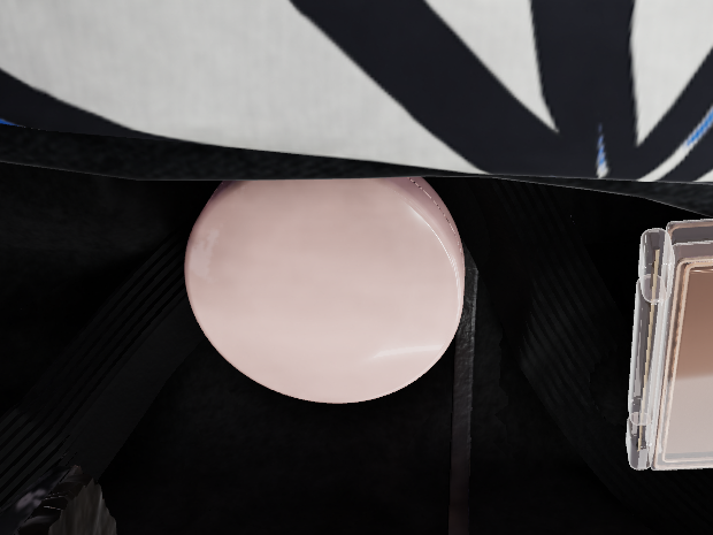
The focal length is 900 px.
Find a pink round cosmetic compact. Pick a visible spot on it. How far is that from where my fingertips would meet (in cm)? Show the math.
Where the fingertips would meet: pixel (436, 499), depth ≈ 11.0 cm
Pink round cosmetic compact: pixel (271, 297), depth ≈ 18.6 cm
Ahead = object depth - fingertip depth = 18.6 - 11.0 = 7.6 cm
Right of the fingertips ≈ -3.5 cm
Down from the fingertips ≈ -2.8 cm
Total distance = √(ahead² + right² + down²) = √(7.6² + (-3.5)² + (-2.8)²) = 8.8 cm
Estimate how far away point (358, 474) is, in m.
0.210
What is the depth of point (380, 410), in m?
0.217
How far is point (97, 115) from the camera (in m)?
0.106
